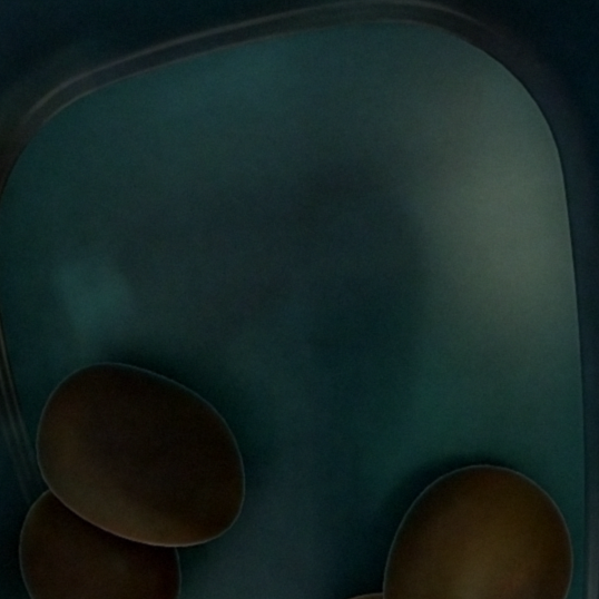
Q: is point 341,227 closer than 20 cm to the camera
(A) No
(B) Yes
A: B
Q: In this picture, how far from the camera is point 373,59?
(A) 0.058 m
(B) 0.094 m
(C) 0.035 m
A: B
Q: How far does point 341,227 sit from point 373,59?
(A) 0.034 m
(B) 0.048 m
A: A
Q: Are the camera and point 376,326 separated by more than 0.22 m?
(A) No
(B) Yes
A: A
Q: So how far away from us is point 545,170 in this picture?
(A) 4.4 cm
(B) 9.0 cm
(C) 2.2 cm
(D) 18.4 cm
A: B
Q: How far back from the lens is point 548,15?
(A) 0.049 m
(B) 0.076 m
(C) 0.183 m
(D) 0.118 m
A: B
